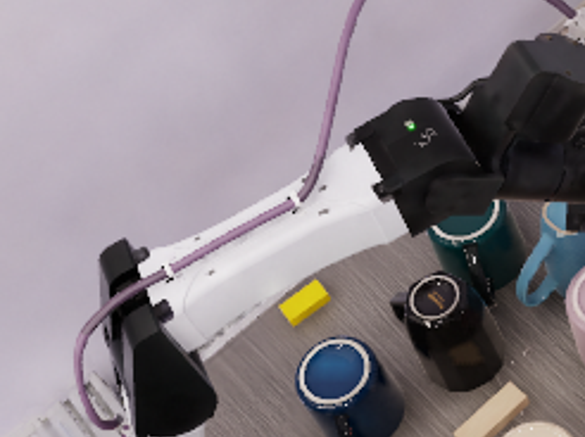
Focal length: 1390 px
Question: How much distance lies between the dark blue mug at pixel (336, 402) and the black mug at pixel (448, 305), point to point?
Answer: 0.5 feet

Question: width check, the black mug at pixel (448, 305) vs 0.5 feet: is it wider
Answer: no

